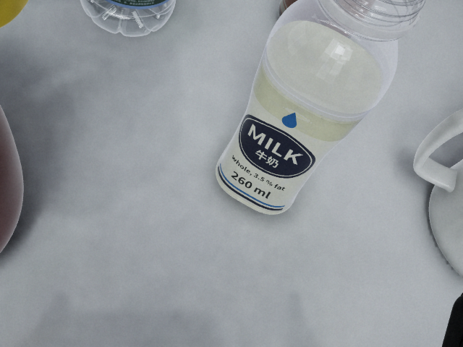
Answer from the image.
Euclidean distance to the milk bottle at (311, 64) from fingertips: 5 inches
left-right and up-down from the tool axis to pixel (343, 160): 3 inches to the right, then 3 inches down
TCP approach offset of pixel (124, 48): 10 inches
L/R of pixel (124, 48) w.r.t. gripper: Left
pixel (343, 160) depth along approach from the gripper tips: 8 inches
